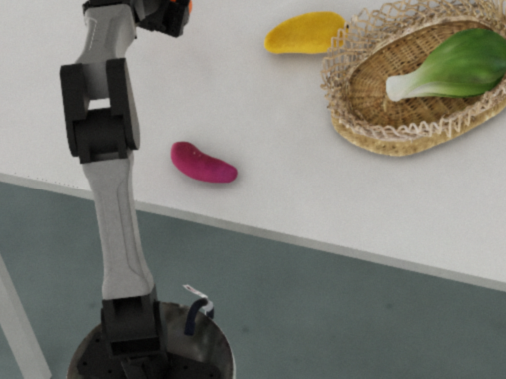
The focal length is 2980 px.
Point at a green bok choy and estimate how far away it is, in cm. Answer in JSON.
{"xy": [475, 65], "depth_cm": 431.7}
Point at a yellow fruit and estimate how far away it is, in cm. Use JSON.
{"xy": [299, 36], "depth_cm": 444.2}
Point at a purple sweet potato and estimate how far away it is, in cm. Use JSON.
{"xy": [188, 162], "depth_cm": 433.9}
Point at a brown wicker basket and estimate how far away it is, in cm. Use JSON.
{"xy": [408, 128], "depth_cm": 428.0}
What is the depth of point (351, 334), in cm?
504.4
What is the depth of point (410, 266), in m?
4.222
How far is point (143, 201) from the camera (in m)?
4.352
